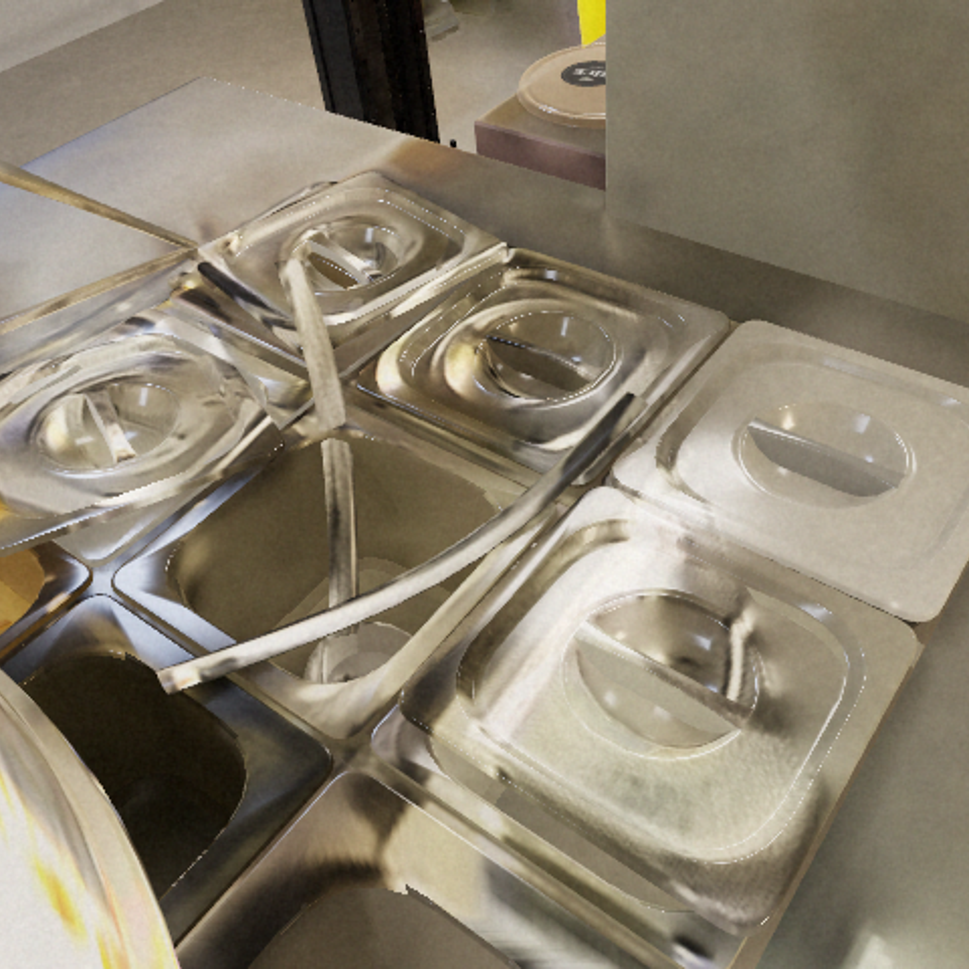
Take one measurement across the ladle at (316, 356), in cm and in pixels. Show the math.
True size ≈ 9.9 cm
Edge pixels: (291, 260), (336, 427)
Size in the image = sqrt((336 - 291)^2 + (427 - 260)^2) = 173 px
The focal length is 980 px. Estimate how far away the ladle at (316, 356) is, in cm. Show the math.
Depth = focal length * true size / size in the image = 980 * 9.9 / 173 = 56.1 cm
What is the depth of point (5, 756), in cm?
25.1
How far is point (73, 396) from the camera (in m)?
0.567
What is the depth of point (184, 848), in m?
0.472
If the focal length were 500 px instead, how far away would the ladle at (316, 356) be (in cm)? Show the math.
Depth = focal length * true size / size in the image = 500 * 9.9 / 173 = 28.6 cm
